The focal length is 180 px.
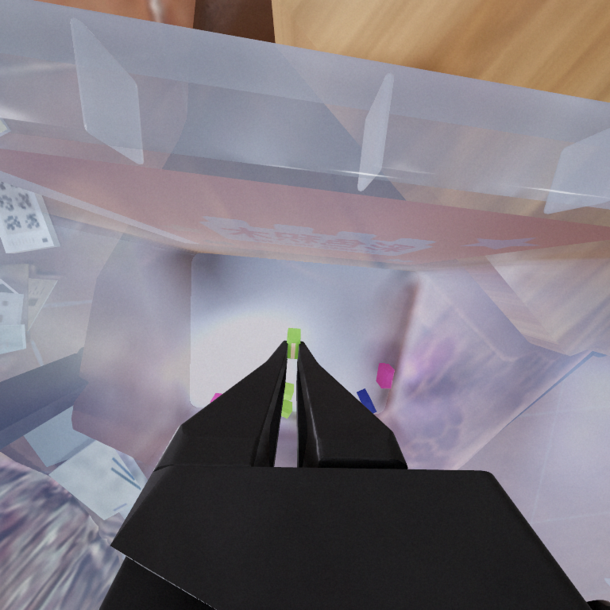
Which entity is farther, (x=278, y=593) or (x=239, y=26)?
(x=239, y=26)

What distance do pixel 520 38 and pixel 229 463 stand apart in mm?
215

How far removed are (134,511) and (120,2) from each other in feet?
3.001

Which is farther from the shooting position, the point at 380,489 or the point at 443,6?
the point at 443,6

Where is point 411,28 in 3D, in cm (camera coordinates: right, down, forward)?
(5.3, -13.6, 9.0)

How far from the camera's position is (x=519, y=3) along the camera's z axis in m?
0.090

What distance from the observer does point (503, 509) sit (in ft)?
0.107

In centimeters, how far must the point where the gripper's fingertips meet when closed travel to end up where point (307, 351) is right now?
2.4

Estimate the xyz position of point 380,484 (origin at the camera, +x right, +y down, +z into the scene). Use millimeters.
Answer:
(14, 34, 35)

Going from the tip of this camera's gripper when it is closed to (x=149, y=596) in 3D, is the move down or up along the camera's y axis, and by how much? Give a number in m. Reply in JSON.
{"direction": "down", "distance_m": 0.048}

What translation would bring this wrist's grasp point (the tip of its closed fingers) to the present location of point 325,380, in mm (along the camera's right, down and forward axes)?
(15, -1, -51)

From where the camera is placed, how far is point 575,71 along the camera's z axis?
0.318 feet

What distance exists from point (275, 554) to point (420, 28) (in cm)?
19.6

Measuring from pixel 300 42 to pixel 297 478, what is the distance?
177mm

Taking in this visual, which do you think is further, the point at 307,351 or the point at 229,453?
the point at 307,351

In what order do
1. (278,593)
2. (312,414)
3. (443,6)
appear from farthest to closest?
(443,6), (312,414), (278,593)

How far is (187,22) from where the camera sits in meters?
0.432

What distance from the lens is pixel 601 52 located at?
96mm

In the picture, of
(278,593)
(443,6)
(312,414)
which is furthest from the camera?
(443,6)

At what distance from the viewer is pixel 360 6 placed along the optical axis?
0.287 feet

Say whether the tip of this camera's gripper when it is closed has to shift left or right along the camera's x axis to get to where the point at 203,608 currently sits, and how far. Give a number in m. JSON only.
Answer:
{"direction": "left", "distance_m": 0.018}

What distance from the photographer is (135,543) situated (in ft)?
0.089

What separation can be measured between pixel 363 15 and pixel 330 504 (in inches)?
7.28

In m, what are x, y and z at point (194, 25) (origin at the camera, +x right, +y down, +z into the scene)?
(-0.062, -0.157, 0.103)

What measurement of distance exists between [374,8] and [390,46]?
0.66 inches

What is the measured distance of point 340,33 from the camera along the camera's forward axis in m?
0.089

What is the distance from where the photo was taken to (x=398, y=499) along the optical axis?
0.034 meters
